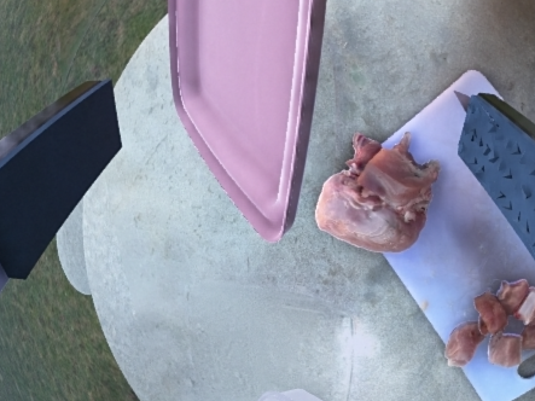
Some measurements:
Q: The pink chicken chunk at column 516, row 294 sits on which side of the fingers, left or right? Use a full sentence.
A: To center on the pink chicken chunk at column 516, row 294, the arm must translate right.
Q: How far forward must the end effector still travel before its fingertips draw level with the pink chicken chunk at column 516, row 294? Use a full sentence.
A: The pink chicken chunk at column 516, row 294 lies ahead of the gripper tips, along the gripper axis, by 9.8 cm.
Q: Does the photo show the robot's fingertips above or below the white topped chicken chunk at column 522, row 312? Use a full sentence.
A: In the photo, the robot's fingertips are above the white topped chicken chunk at column 522, row 312.
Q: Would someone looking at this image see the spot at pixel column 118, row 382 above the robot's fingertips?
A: No.
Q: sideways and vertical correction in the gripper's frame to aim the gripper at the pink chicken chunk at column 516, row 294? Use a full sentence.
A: The in-plane displacement from the gripper axis to the pink chicken chunk at column 516, row 294 amounts to 20.5 cm to the right and 20.7 cm down.
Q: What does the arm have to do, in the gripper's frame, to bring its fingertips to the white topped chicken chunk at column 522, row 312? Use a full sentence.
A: Your fingertips get to the white topped chicken chunk at column 522, row 312 if you move the hand 20.9 cm to the right, 21.7 cm down and 8.3 cm forward.
